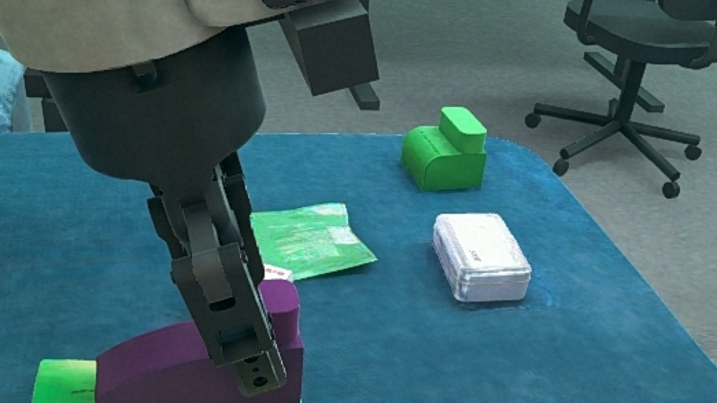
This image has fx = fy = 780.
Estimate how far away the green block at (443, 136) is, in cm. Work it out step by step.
Actual size ~ 8.2 cm
Opposite edges: (443, 108), (443, 188)
Size in pixels = 188 - 108 = 80 px
Distance from the camera = focal length * actual size / size in pixels = 780 * 8.2 / 80 = 79.9 cm
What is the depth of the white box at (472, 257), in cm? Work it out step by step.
Actual size ~ 7.3 cm
Opposite edges: (438, 257), (525, 257)
Size in pixels = 525 - 438 = 87 px
Distance from the camera = focal length * actual size / size in pixels = 780 * 7.3 / 87 = 65.4 cm
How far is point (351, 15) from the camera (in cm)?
26.7
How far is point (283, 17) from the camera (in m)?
0.294
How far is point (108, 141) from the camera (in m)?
0.278
